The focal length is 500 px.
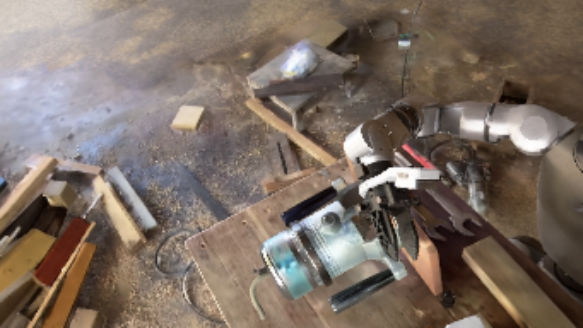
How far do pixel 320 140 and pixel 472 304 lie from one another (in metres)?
1.53

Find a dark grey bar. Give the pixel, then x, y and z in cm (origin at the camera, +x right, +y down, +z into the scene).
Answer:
(221, 214), at (-29.5, 21.2, 207.2)

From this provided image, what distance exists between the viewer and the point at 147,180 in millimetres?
2292

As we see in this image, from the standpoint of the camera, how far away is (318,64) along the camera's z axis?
2.43 meters

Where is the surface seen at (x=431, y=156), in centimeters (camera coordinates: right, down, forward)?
(60.0, -3.1, 218.5)

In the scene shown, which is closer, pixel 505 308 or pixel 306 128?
pixel 505 308

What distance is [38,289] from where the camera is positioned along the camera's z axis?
6.050 ft

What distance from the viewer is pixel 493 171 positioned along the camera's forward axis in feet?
6.86

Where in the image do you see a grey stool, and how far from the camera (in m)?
(329, 64), 2.421 m

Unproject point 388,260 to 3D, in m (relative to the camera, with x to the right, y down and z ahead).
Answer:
(0.160, 0.160, 0.824)

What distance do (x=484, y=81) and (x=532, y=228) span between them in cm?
84.8

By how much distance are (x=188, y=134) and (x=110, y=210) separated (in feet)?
1.85

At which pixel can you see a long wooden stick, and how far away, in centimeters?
[318, 152], 223.6 centimeters

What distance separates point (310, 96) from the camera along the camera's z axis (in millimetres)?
2280

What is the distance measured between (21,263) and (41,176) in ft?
1.43

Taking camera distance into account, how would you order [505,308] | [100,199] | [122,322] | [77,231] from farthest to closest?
[100,199], [77,231], [122,322], [505,308]

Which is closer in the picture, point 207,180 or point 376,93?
point 207,180

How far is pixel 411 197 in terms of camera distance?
0.72 metres

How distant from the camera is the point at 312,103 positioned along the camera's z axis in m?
2.50

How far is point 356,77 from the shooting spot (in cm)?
259.2
